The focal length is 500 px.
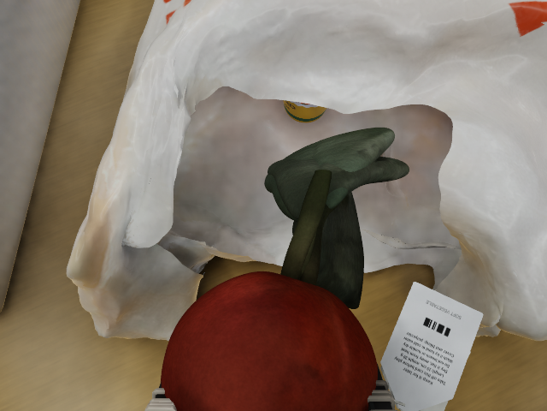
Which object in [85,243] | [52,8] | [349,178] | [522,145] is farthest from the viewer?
[52,8]

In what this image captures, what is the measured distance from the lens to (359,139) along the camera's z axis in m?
0.234

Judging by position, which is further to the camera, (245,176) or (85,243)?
(245,176)

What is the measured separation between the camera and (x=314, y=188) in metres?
0.186

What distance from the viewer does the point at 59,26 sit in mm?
402

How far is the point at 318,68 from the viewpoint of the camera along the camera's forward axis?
321mm

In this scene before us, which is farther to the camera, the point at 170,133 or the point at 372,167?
the point at 170,133

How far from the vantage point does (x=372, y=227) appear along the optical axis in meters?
0.388

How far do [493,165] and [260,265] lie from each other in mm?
180

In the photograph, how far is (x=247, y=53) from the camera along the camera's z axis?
12.02 inches

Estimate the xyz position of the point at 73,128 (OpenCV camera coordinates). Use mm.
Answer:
(-163, -63, 411)

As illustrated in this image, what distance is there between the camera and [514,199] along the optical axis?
27.5cm

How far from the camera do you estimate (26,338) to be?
14.43 inches

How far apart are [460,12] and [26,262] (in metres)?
0.348

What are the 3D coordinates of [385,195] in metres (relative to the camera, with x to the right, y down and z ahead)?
(0.088, -0.008, 0.395)

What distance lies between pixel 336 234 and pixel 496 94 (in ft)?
0.528

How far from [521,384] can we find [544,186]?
15.9 cm
